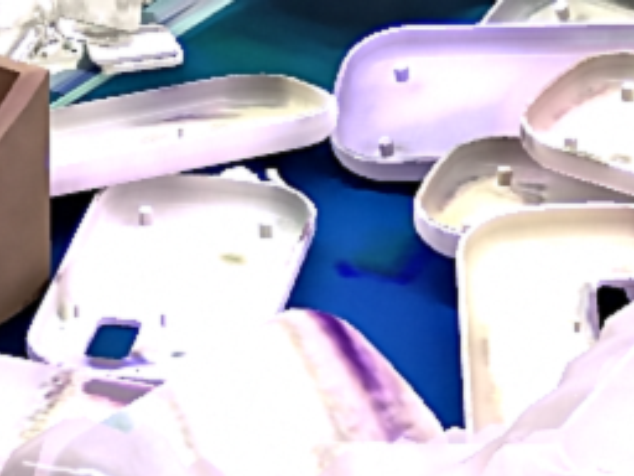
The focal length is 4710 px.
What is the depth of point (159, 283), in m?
0.981
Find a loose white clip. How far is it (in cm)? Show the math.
Location: (164, 43)
Edge pixels: (89, 53), (177, 44)
Size in pixels = √((177 - 89)² + (53 - 44)²) = 88 px
Physical size ≈ 2.0 cm
Depth = focal length × physical size / size in pixels = 4710 × 2.0 / 88 = 107.0 cm
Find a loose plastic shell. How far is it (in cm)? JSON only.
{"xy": [308, 112], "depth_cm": 103.7}
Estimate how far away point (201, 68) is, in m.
1.072
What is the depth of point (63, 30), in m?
1.065
